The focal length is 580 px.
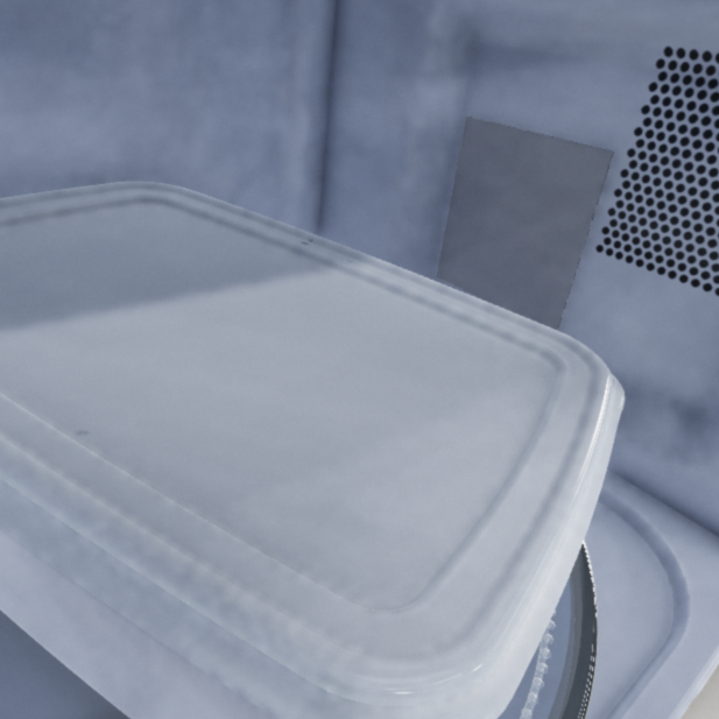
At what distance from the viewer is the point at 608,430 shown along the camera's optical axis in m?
0.137

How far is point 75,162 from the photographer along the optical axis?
23.9 centimetres

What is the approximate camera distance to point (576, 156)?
0.221 m

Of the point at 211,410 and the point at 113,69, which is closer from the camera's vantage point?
the point at 211,410

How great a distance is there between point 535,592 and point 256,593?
42 millimetres

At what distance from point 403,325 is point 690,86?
12.6 centimetres

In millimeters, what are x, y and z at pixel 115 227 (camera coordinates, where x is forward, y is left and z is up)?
(187, 77, 42)

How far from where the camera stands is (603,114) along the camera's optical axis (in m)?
0.211

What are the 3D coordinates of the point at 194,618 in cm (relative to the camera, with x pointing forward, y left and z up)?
(7.8, 2.2, -3.4)

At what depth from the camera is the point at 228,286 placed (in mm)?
165

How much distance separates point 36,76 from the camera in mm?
218

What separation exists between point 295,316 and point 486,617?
95 mm

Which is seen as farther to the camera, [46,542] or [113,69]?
[113,69]

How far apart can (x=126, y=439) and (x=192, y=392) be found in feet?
0.060

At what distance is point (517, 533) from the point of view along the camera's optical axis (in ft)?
0.323

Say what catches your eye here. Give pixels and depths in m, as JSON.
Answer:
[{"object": "white plastic container lid", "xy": [176, 436], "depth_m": 0.108}]

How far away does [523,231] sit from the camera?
246 millimetres

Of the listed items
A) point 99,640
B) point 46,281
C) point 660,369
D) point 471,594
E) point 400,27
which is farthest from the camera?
point 400,27
